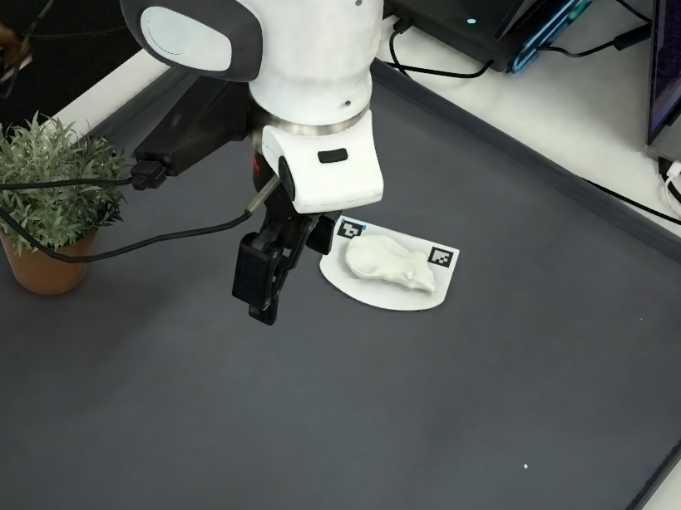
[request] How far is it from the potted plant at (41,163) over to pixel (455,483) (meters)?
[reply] It's about 0.44 m.
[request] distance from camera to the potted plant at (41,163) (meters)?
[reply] The depth is 1.49 m.
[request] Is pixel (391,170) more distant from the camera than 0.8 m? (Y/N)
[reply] Y.
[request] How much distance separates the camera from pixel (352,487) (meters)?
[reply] Its depth is about 1.44 m.
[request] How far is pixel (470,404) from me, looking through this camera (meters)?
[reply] Roughly 1.51 m.
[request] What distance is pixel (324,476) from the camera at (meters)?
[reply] It's roughly 1.45 m from the lens.
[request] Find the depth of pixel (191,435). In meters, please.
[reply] It's 1.46 m away.
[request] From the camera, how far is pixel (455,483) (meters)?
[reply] Pixel (455,483) sits about 1.45 m away.
